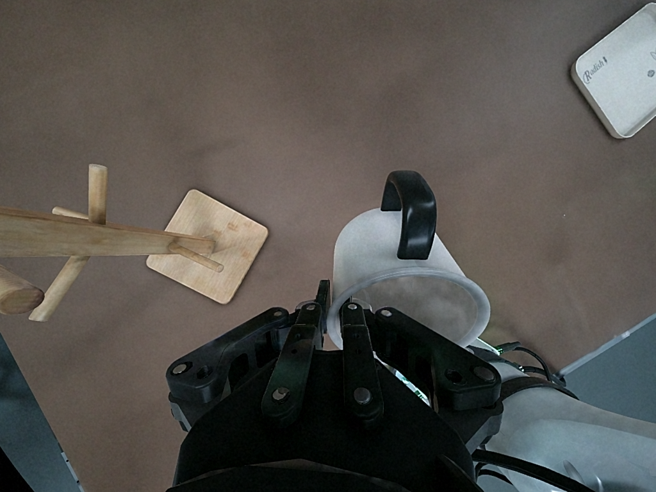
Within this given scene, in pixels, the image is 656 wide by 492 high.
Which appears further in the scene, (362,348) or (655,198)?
(655,198)

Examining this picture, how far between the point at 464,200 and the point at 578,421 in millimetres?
376

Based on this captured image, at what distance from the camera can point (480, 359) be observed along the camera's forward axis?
0.08m

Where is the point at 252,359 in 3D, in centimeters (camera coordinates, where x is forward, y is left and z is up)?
(10.4, 3.8, -5.6)

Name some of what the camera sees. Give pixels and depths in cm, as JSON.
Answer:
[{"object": "wooden cup rack", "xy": [214, 250], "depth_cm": 38.5}]

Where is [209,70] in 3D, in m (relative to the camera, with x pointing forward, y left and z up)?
(0.405, 0.228, 0.338)

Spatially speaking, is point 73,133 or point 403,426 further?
point 73,133

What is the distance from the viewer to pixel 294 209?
0.41m

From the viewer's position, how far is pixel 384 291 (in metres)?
0.21

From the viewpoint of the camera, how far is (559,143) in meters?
0.48

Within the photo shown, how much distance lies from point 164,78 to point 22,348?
53.6 cm

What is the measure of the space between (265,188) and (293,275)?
0.584ft

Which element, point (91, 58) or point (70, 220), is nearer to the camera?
point (70, 220)

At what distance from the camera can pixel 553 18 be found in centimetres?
49.2

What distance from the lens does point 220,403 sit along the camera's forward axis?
0.07 meters

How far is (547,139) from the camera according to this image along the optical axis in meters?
0.48

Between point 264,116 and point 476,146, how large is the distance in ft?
1.49

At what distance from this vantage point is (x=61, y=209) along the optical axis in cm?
22.2
